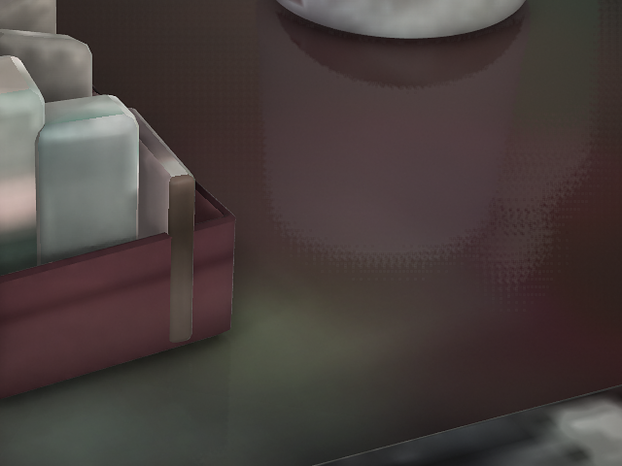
[request] I want to know how far the spot at pixel 441,227 is from the camera. Answer in a sentence.
[reply] The camera is separated from the spot at pixel 441,227 by 578mm.
[request] Estimate how far the spot at pixel 241,16 lies from the maroon tray located at 126,320 in the physical scene. Answer in a sentence.
[reply] A string stretched from the maroon tray located at 126,320 to the spot at pixel 241,16 would measure 217mm.
[request] What is the true 3D distance from the spot at pixel 308,315 to the spot at pixel 351,118? Answer in a sentence.
[reply] The direct distance between the spot at pixel 308,315 and the spot at pixel 351,118 works out to 115mm.
[request] Camera distance of the maroon tray located at 126,320? Answer in a sentence.
[reply] The maroon tray located at 126,320 lies at roughly 502mm from the camera.
